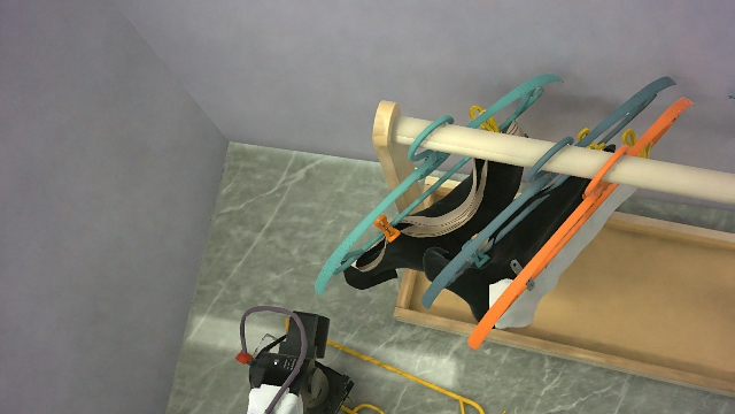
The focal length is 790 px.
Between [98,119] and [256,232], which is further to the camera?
[256,232]

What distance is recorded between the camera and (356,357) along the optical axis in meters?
1.288

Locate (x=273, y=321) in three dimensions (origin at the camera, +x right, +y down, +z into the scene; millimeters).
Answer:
(-157, 192, 1324)

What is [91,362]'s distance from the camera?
1.081 meters

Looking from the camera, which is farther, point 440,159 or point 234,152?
point 234,152

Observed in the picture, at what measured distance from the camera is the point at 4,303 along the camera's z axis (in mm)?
882

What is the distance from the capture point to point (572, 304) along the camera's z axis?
1.256 meters

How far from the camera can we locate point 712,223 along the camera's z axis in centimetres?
126.8

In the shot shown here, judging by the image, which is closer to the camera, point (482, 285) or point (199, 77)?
point (482, 285)

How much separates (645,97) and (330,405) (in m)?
0.626

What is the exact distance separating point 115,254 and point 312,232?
0.364 metres

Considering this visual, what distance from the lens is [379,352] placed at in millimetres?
1284

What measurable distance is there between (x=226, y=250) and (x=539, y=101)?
61.5 centimetres

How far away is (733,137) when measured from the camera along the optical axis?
102.5 cm

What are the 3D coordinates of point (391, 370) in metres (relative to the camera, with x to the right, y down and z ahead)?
(0.038, 0.265, 1.274)

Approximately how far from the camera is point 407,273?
1.258 metres

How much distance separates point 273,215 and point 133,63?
398mm
